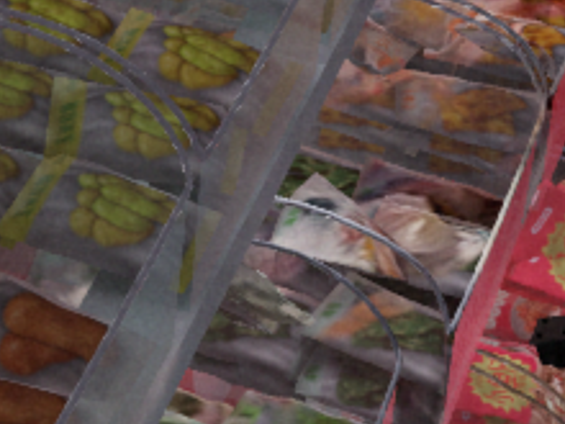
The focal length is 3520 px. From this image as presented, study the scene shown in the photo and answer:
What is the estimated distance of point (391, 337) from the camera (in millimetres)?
1884

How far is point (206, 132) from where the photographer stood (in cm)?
170.6

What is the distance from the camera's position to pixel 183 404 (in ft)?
6.293

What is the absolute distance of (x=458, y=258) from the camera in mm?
2066

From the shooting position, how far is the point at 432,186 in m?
2.131

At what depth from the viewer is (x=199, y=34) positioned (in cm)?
177.0

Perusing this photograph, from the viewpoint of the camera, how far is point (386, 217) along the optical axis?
209.3 centimetres

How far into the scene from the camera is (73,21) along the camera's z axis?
177.8 centimetres

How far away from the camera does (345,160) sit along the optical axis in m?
2.162
